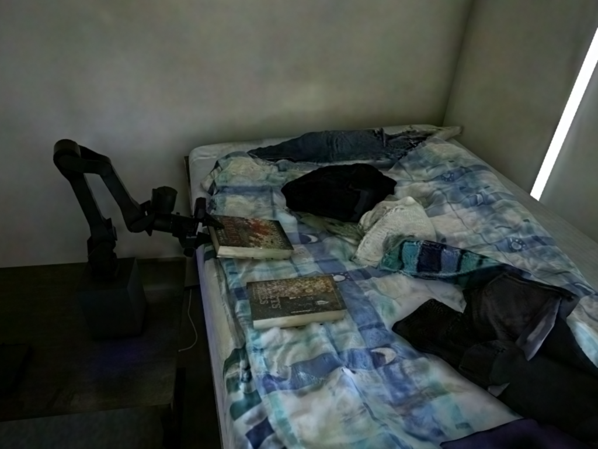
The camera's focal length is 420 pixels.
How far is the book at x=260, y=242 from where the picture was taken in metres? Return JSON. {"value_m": 1.28}
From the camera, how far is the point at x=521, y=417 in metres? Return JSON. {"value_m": 0.90}
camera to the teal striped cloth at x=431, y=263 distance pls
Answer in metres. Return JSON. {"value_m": 1.26}
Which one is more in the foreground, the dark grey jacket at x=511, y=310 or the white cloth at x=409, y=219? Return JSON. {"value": "dark grey jacket"}
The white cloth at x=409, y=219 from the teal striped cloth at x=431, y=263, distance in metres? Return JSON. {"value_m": 0.19}
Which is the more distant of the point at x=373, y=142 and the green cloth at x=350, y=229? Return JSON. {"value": "point at x=373, y=142"}
